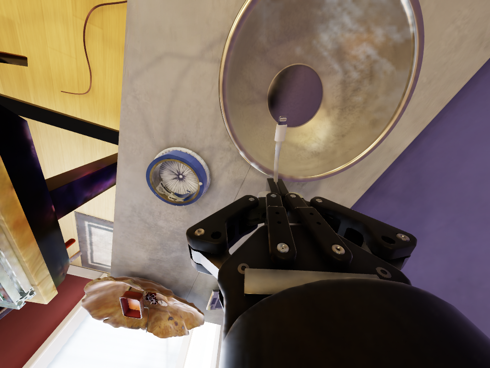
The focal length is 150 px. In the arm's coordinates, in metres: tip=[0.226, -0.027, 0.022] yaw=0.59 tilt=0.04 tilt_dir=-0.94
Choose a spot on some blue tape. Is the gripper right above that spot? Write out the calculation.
Blue tape: pixel (157, 187)
Where the gripper would land: (269, 175)
Gap right in the picture ~ -0.184 m
Gap up in the picture ~ -0.048 m
Picture right, in the arm's axes = (cos(yaw), sin(yaw)) = (cos(0.59), sin(0.59)) = (0.831, 0.556)
Picture up, in the arm's axes = (-sin(yaw), cos(yaw)) = (-0.556, 0.831)
Move = gap right * picture right + gap up * picture up = -0.184 * (0.831, 0.556) + (-0.048) * (-0.556, 0.831) = (-0.126, -0.142) m
New position = tip + move = (0.226, -0.027) + (-0.126, -0.142) = (0.100, -0.169) m
Distance to move = sqrt((-0.126)**2 + (-0.142)**2) = 0.190 m
Lined up (within 0.02 m)? 0.190 >= 0.02, so no
